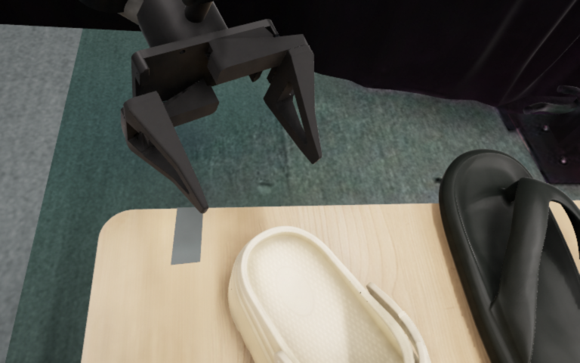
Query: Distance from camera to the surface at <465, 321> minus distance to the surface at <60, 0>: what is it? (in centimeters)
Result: about -89.5 centimetres
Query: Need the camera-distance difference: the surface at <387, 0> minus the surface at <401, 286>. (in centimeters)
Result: about 82.1 centimetres
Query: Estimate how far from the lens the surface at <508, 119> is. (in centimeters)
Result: about 144.7 centimetres
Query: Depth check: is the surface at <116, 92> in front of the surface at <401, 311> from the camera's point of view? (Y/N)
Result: N
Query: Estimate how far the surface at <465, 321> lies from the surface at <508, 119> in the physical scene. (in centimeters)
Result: about 130.3 centimetres
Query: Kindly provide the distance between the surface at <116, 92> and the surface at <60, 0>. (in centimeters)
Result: about 33.8 centimetres
